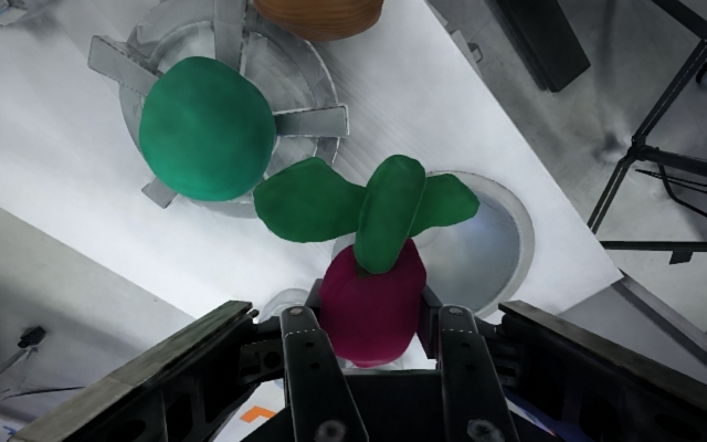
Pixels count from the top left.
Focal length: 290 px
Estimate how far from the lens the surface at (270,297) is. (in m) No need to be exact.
0.26m or so.
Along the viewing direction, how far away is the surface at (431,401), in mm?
Maybe 64mm.
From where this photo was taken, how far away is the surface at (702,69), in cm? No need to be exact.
I'd estimate 57cm.
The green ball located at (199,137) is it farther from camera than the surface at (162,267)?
nope
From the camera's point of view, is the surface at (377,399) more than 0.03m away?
yep
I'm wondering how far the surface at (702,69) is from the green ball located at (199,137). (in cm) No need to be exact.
Roughly 92cm.
